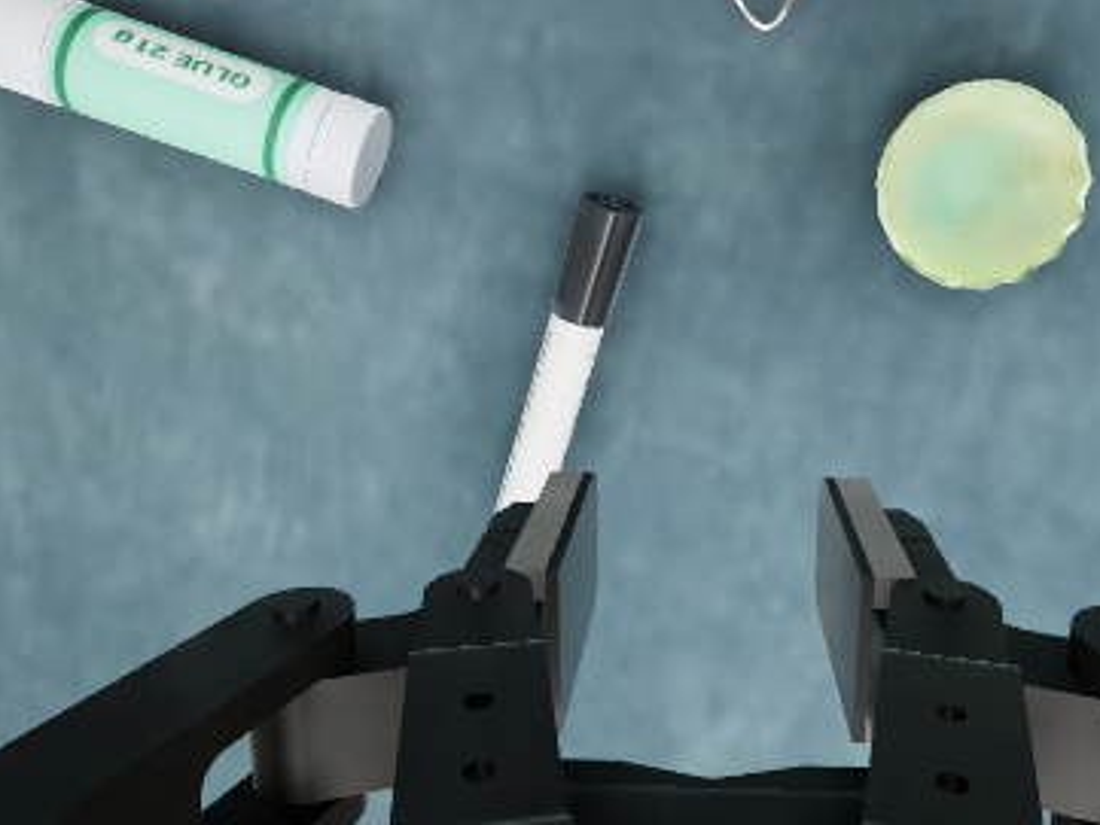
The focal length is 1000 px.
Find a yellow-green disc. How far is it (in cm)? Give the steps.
Pixel: (1016, 187)
Endpoints: (877, 184), (1090, 184)
Size in pixels = 1090 - 877 = 213 px
Actual size ≈ 4.7 cm
Depth = focal length * actual size / size in pixels = 1000 * 4.7 / 213 = 22.1 cm
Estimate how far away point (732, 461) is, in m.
0.277
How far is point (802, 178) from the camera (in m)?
0.251
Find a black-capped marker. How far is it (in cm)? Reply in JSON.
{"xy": [559, 369], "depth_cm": 25.4}
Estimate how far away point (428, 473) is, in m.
0.282
